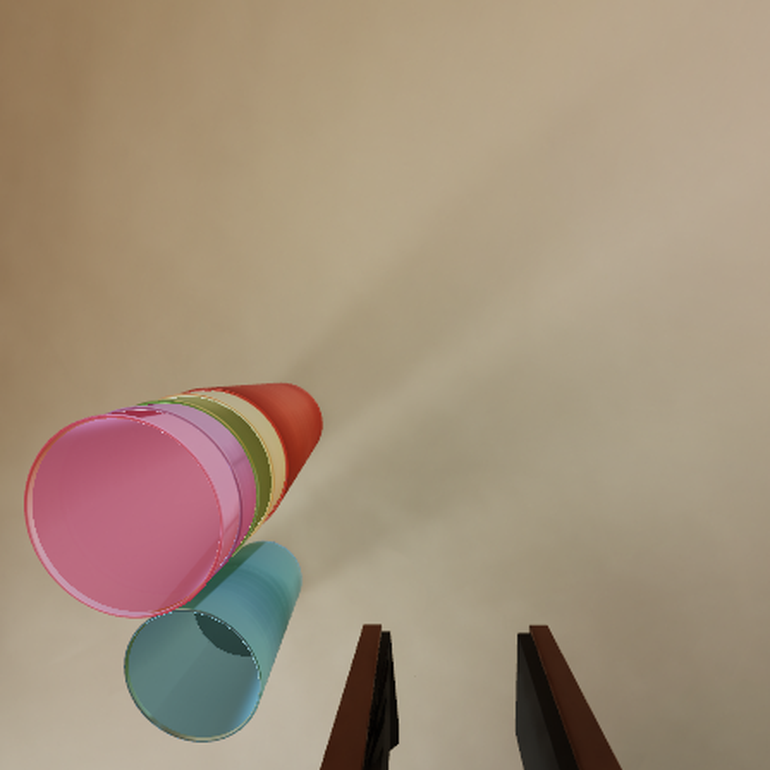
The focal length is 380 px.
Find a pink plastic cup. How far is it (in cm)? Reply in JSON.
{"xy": [129, 504], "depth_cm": 17.4}
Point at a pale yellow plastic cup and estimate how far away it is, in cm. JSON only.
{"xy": [268, 437], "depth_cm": 17.5}
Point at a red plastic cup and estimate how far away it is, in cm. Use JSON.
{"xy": [299, 439], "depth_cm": 20.7}
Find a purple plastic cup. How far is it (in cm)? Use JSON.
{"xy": [227, 446], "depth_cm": 14.8}
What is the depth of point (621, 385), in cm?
24.9
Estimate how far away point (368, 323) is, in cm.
25.9
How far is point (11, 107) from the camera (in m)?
0.265
